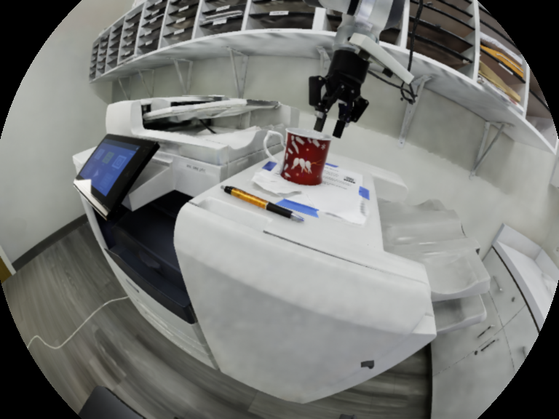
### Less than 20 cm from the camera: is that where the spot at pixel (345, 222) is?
no

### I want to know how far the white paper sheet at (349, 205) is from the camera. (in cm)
32.7 cm

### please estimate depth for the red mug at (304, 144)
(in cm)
32.8 cm

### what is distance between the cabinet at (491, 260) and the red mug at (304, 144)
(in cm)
122.8 cm

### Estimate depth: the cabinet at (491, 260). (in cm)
61.5 cm

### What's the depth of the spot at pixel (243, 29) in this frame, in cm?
46.5 cm

